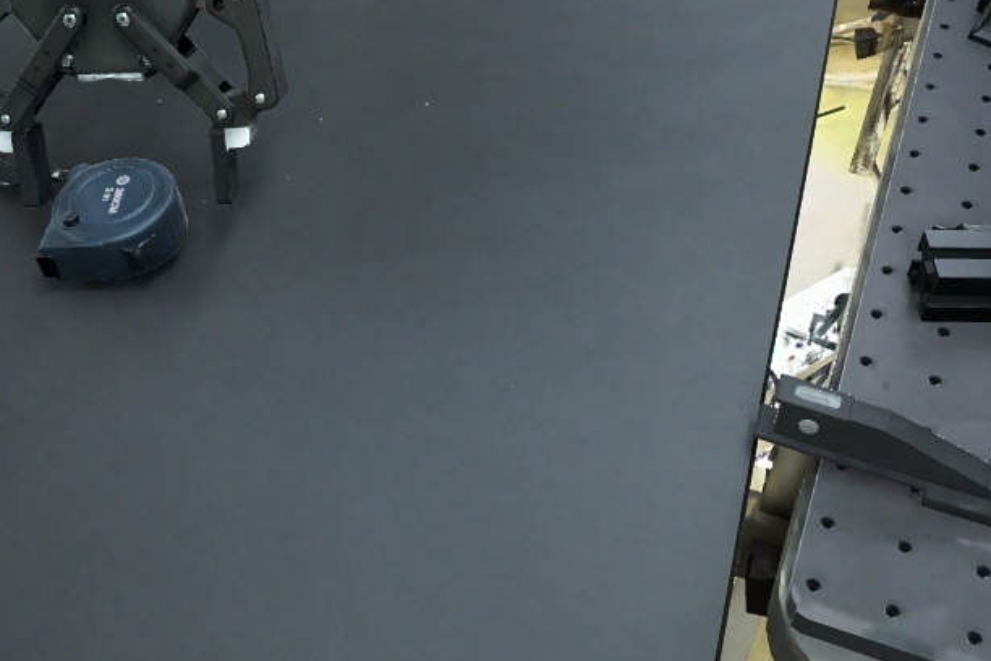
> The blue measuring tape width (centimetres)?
The blue measuring tape: about 6.3 cm.
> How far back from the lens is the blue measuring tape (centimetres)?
Its depth is about 56.6 cm.
